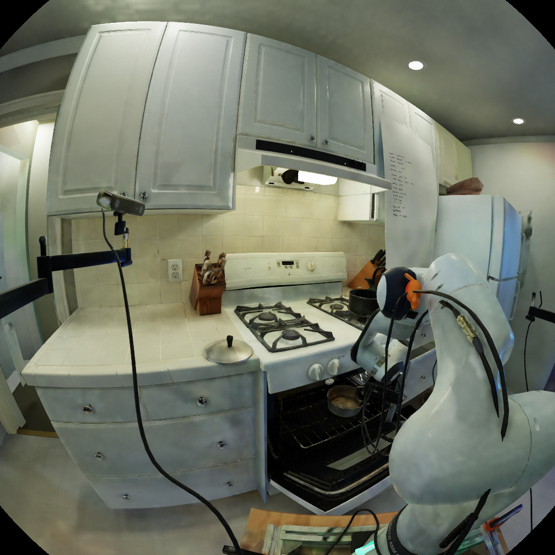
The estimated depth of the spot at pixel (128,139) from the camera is 70 cm.
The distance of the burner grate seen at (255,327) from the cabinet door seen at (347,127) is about 107 cm.
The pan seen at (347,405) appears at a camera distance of 92 cm.
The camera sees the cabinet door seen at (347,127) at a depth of 107 cm.
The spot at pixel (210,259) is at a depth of 123 cm.
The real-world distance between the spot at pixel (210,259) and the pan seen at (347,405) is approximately 95 cm.
